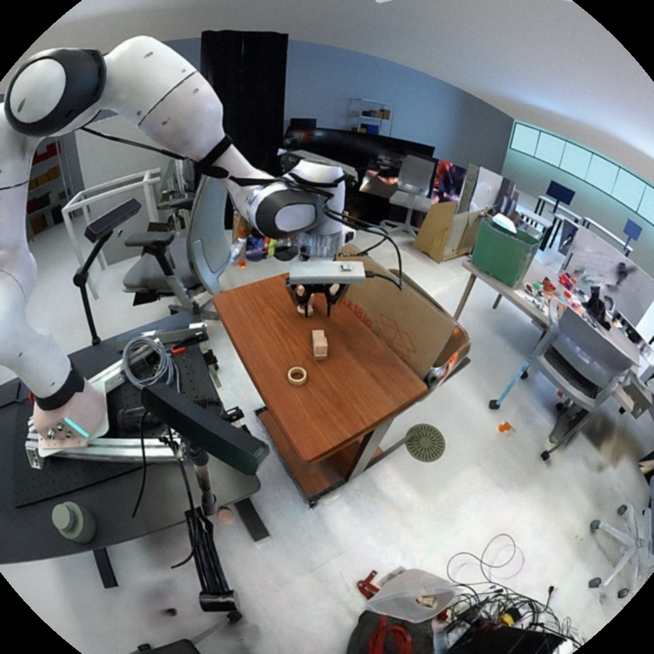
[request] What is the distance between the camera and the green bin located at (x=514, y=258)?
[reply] roughly 127.6 centimeters
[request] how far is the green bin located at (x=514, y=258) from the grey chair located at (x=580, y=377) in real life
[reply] roughly 74.6 centimeters
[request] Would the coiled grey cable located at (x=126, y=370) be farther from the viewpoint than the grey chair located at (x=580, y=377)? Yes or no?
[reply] no
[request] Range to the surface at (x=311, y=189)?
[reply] roughly 39.7 centimeters
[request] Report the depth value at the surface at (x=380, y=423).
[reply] roughly 56.8 centimeters
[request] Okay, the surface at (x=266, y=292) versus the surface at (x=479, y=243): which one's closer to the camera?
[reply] the surface at (x=266, y=292)
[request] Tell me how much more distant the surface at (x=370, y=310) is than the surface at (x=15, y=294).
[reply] roughly 54.5 centimeters
